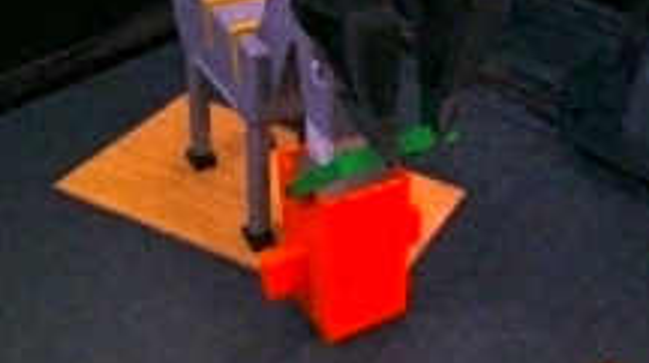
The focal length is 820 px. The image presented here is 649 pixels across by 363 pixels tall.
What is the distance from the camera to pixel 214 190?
604mm

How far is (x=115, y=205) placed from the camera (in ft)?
1.95

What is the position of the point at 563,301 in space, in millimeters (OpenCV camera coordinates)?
(154, 78, 512)

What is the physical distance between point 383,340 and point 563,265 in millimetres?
140

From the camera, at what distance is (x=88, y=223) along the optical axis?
1.922 ft

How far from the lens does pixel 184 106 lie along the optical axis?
689 millimetres

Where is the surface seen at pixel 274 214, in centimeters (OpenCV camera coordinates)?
(-3.2, 2.3, 58.1)

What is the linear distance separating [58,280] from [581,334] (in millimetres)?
326

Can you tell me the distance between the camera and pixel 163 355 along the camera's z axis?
492 millimetres

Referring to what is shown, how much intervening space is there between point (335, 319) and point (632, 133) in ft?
0.96

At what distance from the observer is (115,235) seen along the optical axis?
0.58 m

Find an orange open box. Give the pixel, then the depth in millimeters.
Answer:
(359, 202), 431 millimeters

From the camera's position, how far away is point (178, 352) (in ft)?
1.62

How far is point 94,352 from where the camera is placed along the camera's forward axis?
496 millimetres
